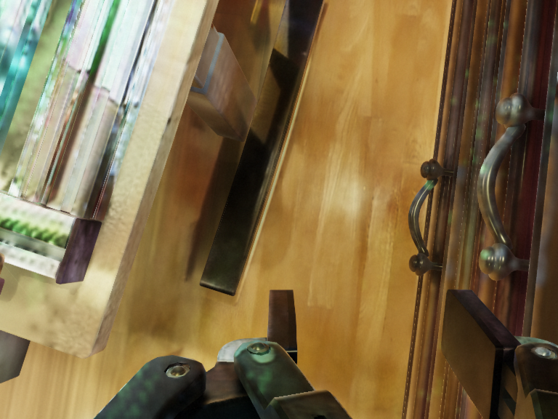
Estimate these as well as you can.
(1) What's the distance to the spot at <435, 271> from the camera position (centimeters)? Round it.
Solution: 44cm.
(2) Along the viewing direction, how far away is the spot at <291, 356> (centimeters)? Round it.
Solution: The spot at <291, 356> sits about 12cm away.
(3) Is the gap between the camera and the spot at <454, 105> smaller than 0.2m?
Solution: nope
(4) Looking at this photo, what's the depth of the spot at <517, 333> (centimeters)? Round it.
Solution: Somewhere near 27cm.
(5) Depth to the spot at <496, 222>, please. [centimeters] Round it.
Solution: It's roughly 26cm from the lens.
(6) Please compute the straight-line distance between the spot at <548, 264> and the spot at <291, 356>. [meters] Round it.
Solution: My estimate is 0.15m.
